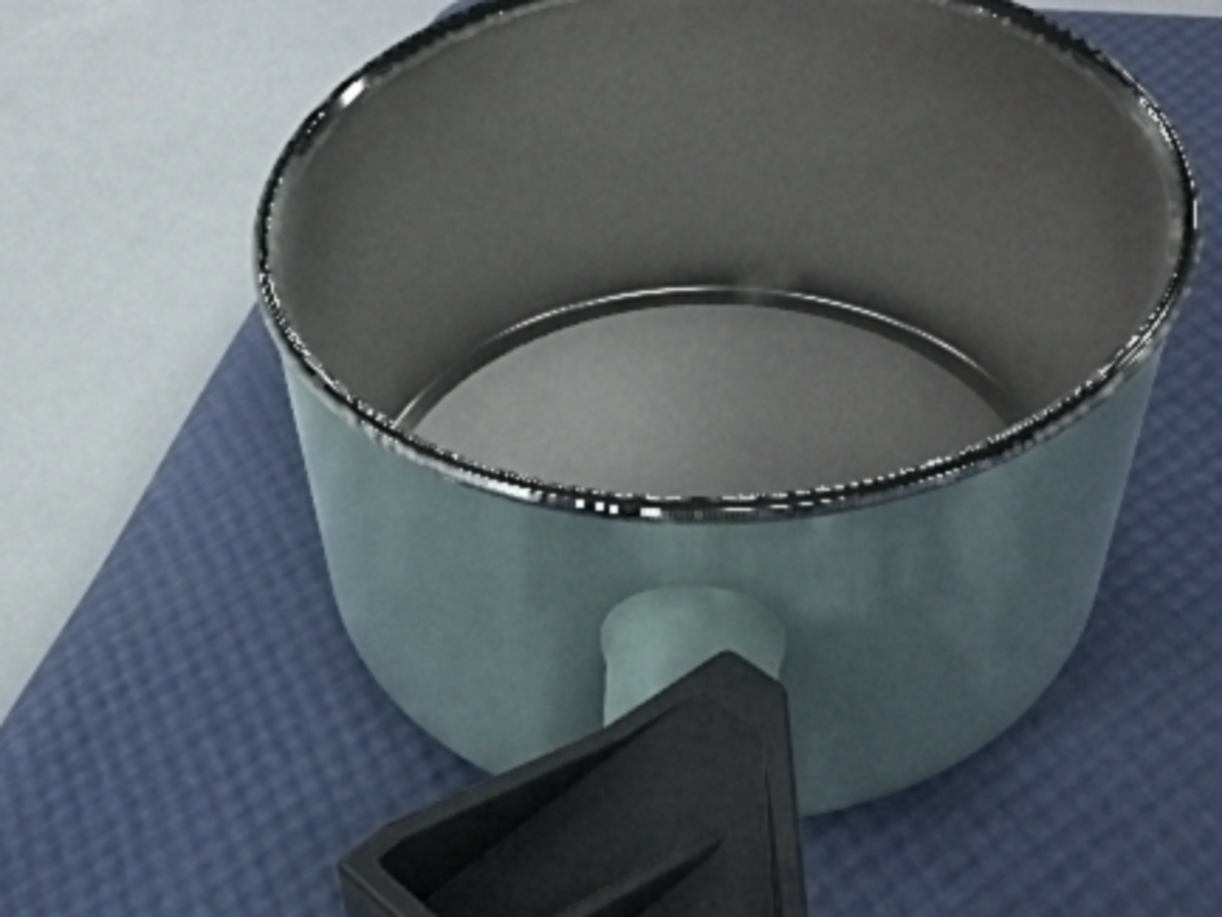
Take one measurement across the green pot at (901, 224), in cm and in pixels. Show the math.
Real span ≈ 15.1 cm
Opposite edges: (259, 309), (1139, 431)
Apparent span = √((1139 - 259)² + (431 - 309)²) = 888 px
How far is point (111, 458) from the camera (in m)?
0.45
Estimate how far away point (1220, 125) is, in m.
0.45
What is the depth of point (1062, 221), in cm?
35.2
